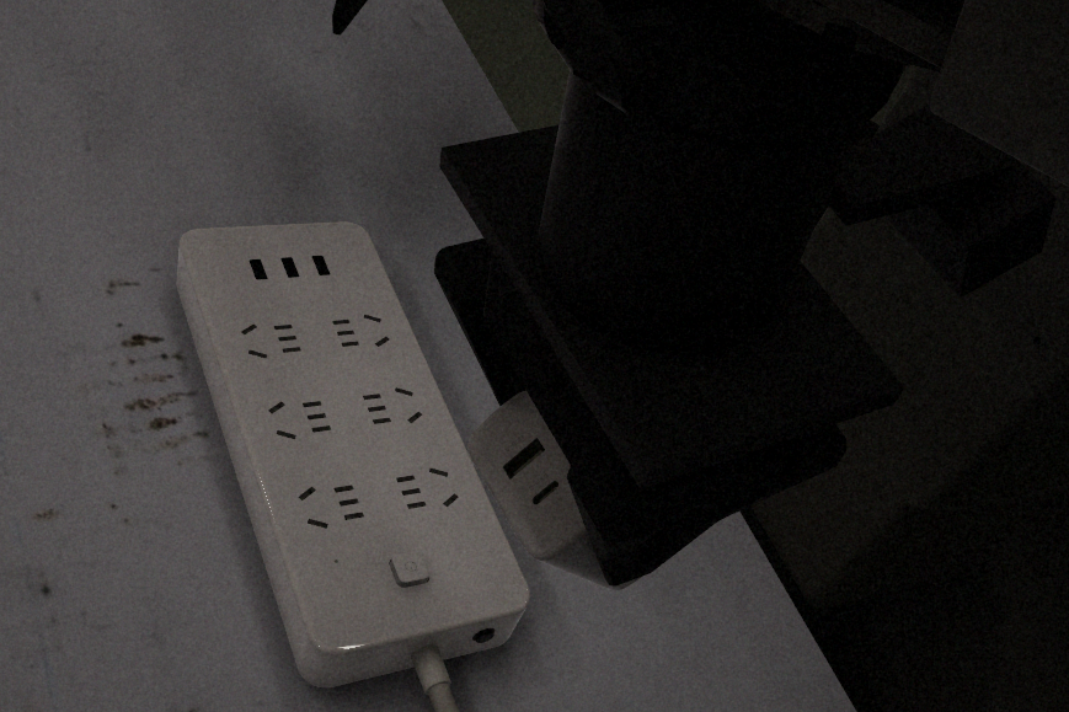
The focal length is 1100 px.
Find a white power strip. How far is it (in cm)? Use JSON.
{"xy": [395, 508], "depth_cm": 41.7}
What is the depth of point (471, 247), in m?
0.29
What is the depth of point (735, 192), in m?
0.20
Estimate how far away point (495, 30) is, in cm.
199.5
